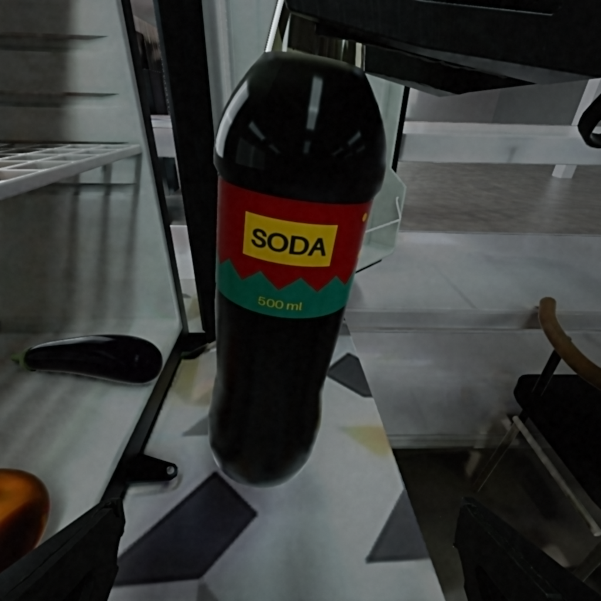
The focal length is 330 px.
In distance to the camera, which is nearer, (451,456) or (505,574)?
(505,574)

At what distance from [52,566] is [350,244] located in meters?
0.113

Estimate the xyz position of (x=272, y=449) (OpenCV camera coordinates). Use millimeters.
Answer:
(-14, 73, 161)

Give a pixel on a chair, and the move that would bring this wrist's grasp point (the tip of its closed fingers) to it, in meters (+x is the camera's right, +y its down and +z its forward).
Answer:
[578, 417], offset (0.655, 0.216, 0.689)

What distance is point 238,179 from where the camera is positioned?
10.7 cm

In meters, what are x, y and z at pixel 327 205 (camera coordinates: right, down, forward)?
(0.009, -0.031, 0.107)

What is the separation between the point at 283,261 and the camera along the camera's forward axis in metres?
0.115

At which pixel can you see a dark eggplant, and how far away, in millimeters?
(131,353), 321 millimeters

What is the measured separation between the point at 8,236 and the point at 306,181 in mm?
413

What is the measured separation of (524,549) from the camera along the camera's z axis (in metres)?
0.068

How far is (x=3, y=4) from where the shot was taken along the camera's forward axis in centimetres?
26.7

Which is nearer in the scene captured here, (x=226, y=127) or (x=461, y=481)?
(x=226, y=127)

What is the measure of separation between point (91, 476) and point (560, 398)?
0.996 metres

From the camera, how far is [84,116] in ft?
1.015

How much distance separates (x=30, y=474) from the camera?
0.212 m

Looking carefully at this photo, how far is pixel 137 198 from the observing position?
1.146 ft

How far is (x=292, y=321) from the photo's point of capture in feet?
0.417

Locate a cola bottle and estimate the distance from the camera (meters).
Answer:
(287, 126), 0.096 meters

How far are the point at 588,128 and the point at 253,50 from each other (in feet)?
1.127

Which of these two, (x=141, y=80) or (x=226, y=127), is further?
(x=141, y=80)
